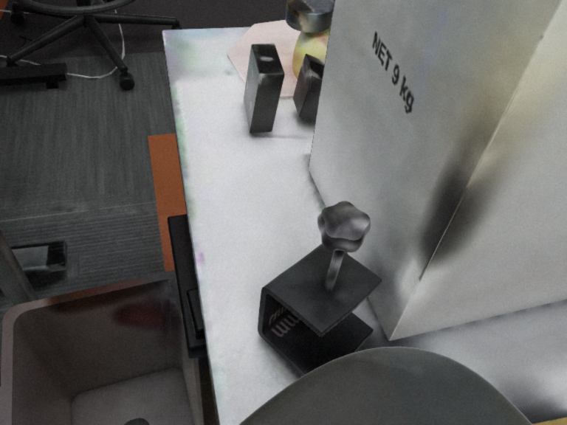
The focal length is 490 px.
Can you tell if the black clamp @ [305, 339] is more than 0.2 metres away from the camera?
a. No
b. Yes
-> b
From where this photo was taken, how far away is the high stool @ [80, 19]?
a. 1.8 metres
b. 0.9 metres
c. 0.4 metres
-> a
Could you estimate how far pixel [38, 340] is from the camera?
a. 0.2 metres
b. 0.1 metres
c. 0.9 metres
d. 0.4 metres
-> c
